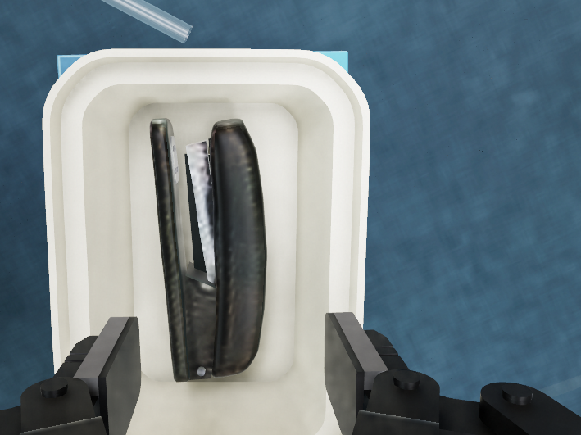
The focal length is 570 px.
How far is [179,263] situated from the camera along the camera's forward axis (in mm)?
251

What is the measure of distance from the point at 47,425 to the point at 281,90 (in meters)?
0.170

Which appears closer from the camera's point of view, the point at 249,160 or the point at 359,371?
the point at 359,371

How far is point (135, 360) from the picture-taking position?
14.6 centimetres

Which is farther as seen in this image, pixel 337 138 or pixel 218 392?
pixel 218 392

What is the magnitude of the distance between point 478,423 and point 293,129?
18.5cm

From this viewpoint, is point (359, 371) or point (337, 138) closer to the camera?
point (359, 371)

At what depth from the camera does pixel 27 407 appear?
3.92 inches

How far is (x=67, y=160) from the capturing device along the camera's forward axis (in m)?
0.220

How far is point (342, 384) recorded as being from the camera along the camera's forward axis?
0.133m

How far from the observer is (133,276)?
27.9 centimetres

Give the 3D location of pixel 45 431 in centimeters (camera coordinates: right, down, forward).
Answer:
(-3.7, 3.2, 8.4)

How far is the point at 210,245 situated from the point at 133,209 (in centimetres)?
4.6

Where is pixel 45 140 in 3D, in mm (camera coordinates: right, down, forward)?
(-93, -29, 210)

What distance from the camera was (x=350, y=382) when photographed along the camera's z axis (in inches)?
4.91

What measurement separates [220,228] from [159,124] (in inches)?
2.06

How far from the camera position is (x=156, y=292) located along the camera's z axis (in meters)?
0.282
